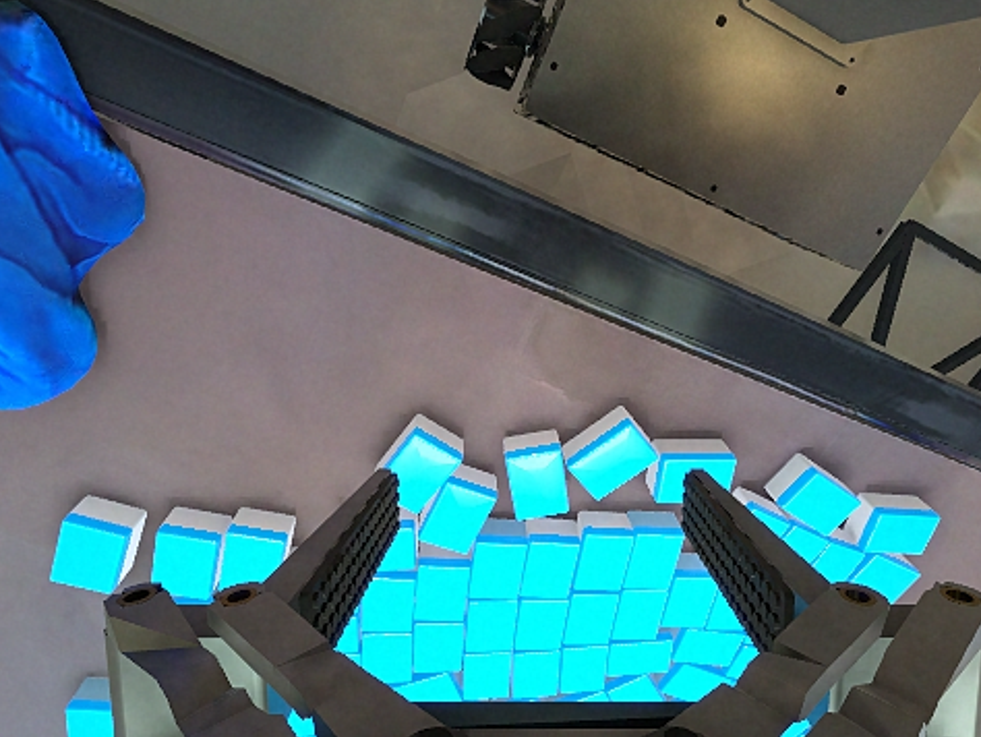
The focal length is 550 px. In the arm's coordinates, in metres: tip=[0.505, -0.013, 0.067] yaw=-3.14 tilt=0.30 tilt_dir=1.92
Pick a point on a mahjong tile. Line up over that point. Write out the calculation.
Mahjong tile: pixel (826, 495)
Where the gripper would land: (510, 331)
Error right in the picture ≈ 0.218 m
Error up in the picture ≈ -0.122 m
Picture right, in the arm's axes = (cos(yaw), sin(yaw)) = (cos(-3.14), sin(-3.14)) = (-1.000, -0.002)
Picture up, in the arm's axes = (-sin(yaw), cos(yaw)) = (0.002, -1.000)
Move = error right × picture right + error up × picture up = 0.218 × (-1.000, -0.002) + (-0.122) × (0.002, -1.000) = (-0.218, 0.122) m
Target = tip + move = (0.505, -0.013) + (-0.218, 0.122) = (0.287, 0.109) m
Length of the move = √((-0.218)² + 0.122²) = 0.250 m
Lined up before the move (within 0.02 m)? 0.250 ≥ 0.02, so no
